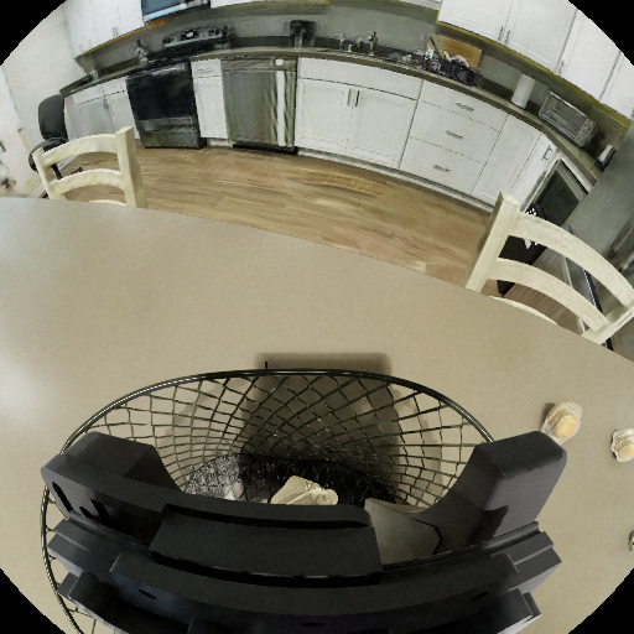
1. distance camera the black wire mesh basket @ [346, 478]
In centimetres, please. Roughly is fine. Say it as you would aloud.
Seventeen centimetres
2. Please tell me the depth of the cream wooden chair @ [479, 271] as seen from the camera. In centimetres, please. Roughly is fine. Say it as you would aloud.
Forty-one centimetres
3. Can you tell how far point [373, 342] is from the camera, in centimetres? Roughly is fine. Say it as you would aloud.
Twenty-three centimetres
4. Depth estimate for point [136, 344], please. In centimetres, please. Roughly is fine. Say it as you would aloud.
Twenty-one centimetres
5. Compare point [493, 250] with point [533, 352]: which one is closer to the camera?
Point [533, 352]
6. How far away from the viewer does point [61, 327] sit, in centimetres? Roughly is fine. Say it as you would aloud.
Twenty-one centimetres
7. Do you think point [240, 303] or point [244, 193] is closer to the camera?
Point [240, 303]
